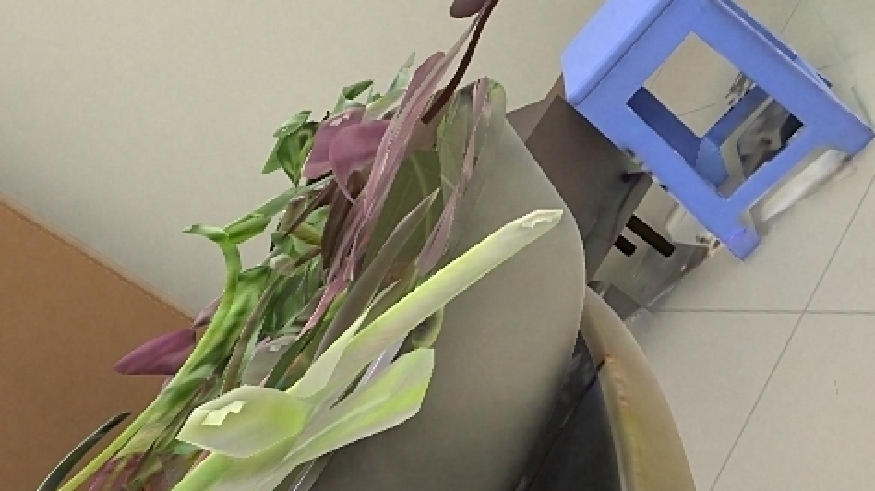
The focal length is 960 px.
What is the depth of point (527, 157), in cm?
26.9
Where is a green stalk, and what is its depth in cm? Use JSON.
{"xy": [521, 235], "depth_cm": 16.0}
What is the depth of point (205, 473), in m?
0.179
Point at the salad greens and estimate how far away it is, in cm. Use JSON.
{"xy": [414, 146], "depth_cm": 25.1}
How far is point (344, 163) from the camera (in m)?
0.205
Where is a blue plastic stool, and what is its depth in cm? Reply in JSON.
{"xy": [671, 159], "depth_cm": 169.6}
